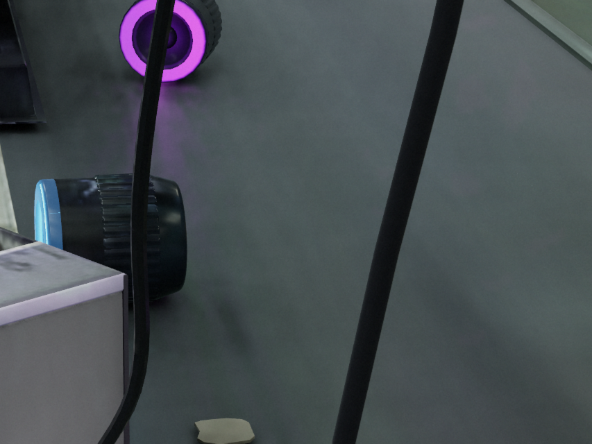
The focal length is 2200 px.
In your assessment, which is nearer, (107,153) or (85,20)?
(107,153)

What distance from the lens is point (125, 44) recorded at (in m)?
1.405

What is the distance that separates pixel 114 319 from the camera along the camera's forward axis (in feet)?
1.960

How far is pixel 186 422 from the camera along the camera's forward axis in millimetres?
883

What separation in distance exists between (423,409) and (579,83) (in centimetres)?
57.1

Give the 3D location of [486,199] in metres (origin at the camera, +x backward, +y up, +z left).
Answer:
(-1.180, 0.012, -0.102)

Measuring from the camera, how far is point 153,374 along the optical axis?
0.932m

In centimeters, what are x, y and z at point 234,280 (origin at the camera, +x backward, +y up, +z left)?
(-104.8, -2.8, 2.9)

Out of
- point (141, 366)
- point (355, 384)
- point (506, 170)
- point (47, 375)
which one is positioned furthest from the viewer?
point (506, 170)

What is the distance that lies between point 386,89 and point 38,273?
829 mm

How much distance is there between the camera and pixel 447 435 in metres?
0.873

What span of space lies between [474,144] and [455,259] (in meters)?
0.213

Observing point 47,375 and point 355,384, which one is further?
point 47,375

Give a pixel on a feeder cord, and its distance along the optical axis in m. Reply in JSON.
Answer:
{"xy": [126, 406], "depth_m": 0.470}

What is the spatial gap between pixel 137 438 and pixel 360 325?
0.605 m

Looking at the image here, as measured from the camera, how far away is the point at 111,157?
1.248 meters

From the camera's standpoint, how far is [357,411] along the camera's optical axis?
275mm

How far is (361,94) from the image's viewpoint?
4.575ft
